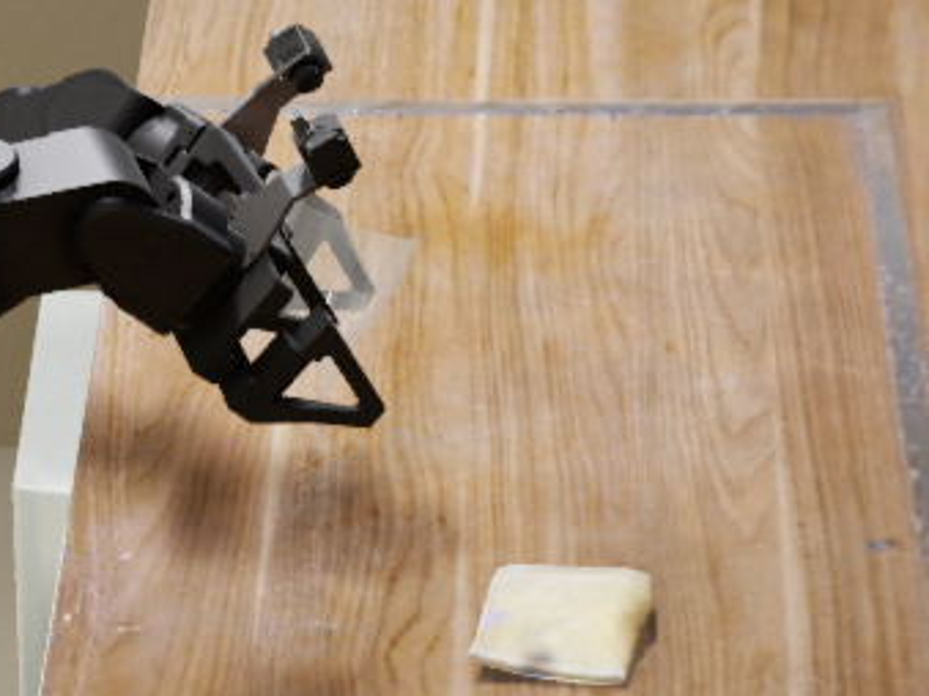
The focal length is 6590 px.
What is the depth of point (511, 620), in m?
3.44
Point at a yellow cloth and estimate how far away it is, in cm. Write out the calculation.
Position in the image: (598, 606)
Opposite edges: (482, 613), (643, 629)
Size in pixels = sqrt((643 - 482)**2 + (629 - 613)**2) = 162 px
Actual size ~ 8.5 cm
Distance = focal length * actual size / size in pixels = 6590 * 8.5 / 162 = 345.8 cm
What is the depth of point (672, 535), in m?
3.57
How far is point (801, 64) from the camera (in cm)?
417.1
